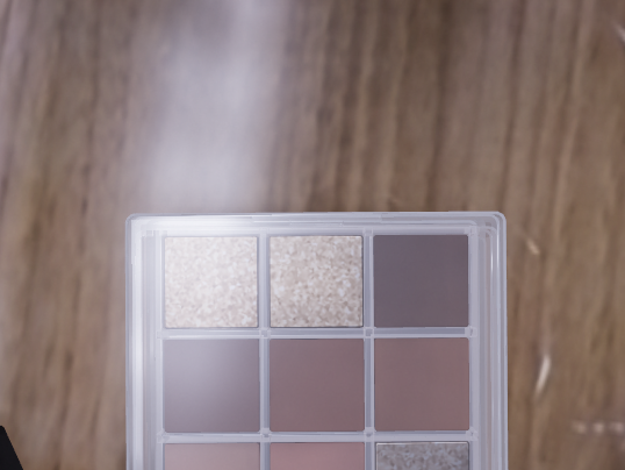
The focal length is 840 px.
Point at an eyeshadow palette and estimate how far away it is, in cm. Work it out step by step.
Location: (361, 390)
Opposite edges: (125, 379), (507, 379)
Size in the image = 507 − 125 = 382 px
Actual size ≈ 6.8 cm
Distance = focal length × actual size ÷ size in the image = 840 × 6.8 ÷ 382 = 15.0 cm
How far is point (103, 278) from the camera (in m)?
0.162
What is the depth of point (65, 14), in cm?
16.2
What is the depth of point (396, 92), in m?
0.163
